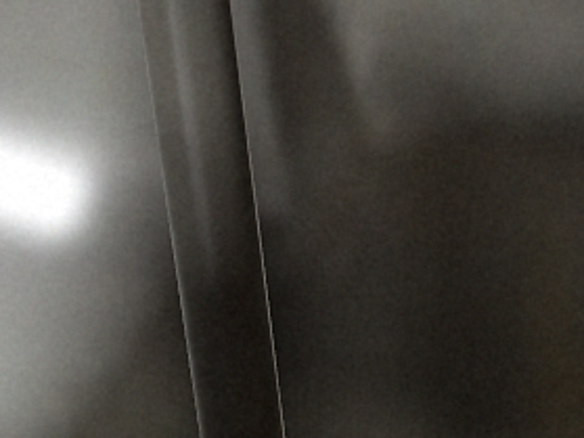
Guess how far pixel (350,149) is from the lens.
It's 9.7 cm away.

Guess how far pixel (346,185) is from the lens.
It's 9.8 cm away.

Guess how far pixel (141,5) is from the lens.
It's 7.8 cm away.

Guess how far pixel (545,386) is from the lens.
It's 10.3 cm away.

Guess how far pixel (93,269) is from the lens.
It's 10.1 cm away.

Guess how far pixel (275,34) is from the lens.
It's 9.5 cm away.

